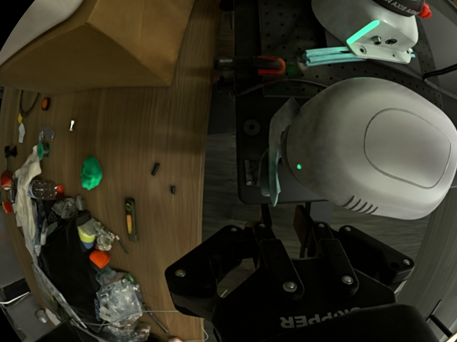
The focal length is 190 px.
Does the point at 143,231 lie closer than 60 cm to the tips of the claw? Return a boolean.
True
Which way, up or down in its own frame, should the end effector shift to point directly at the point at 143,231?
Down.
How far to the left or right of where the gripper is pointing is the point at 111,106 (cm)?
35.7 cm to the left.
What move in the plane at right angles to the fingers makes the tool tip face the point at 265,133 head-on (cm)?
0.4 cm to the left, 6.4 cm up.
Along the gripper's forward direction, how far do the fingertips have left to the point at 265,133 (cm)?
About 14.3 cm.
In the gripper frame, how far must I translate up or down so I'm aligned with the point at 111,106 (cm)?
14.5 cm up.
